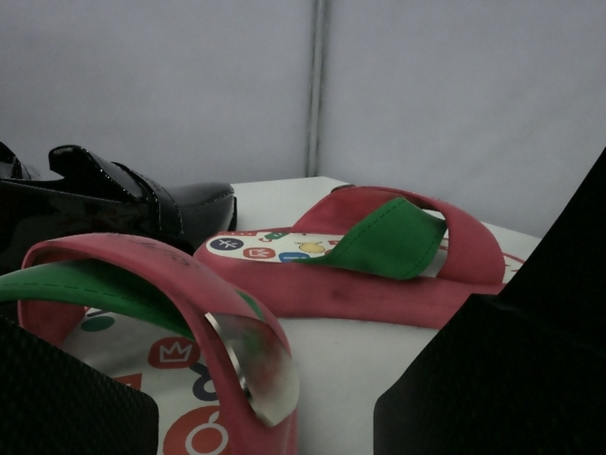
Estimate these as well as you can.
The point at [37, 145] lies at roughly 49.6 centimetres from the camera.
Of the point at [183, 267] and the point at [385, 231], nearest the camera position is the point at [183, 267].
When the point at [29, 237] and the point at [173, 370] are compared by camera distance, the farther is the point at [29, 237].
